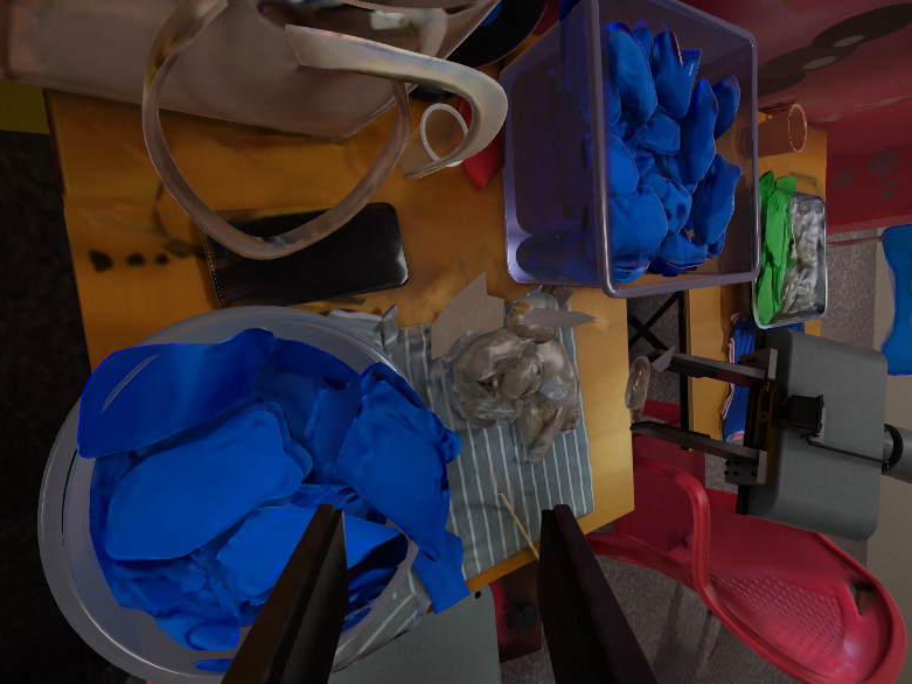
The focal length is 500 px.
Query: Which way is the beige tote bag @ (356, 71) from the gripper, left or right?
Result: Left
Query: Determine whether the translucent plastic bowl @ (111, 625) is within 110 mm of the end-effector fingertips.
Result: Nope
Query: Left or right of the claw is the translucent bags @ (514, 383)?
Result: Right
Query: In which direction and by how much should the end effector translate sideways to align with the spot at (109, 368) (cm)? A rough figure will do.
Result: Left by 17 cm
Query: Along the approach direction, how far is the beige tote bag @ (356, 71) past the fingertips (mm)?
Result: Around 116 mm
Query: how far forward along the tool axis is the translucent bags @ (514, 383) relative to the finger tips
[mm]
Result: Around 359 mm
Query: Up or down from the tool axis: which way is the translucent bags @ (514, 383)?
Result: Down
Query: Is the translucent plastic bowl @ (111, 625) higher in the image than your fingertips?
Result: Nope
